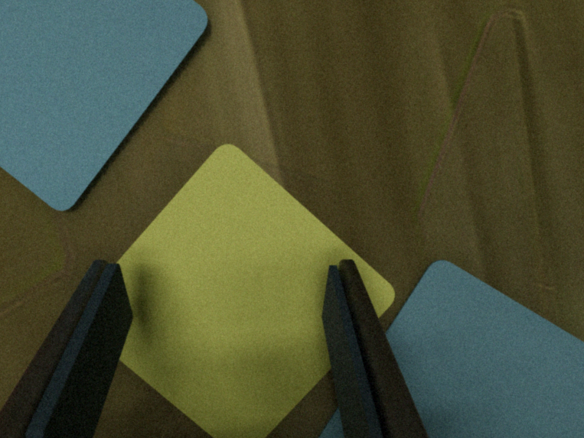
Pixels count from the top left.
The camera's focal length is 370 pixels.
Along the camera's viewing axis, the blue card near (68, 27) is 105 millimetres out.
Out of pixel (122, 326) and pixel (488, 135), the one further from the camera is pixel (488, 135).
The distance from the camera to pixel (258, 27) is 113 millimetres.
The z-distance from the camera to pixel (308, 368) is 128 millimetres.
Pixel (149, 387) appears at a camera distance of 124 millimetres.
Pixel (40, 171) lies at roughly 109 millimetres from the camera.
